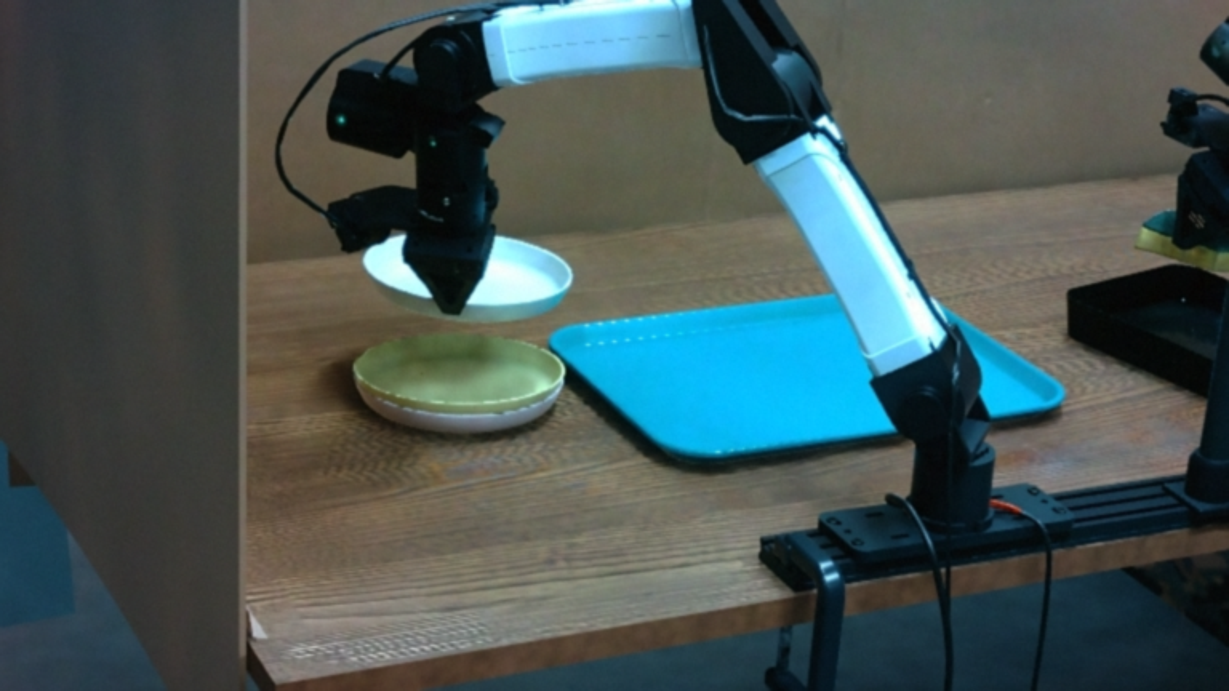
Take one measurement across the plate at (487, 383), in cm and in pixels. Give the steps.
Actual size ≈ 18.3 cm
Edges: (355, 375), (562, 375)
Size in the image = 562 − 355 = 207 px
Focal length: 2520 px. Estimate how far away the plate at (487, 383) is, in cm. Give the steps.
Depth = focal length × actual size / size in the image = 2520 × 18.3 / 207 = 222.8 cm
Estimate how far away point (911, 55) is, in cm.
274.3
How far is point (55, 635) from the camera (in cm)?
326.8
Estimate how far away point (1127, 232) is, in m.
2.75
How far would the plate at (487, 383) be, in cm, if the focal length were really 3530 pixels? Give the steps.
Depth = focal length × actual size / size in the image = 3530 × 18.3 / 207 = 312.1 cm
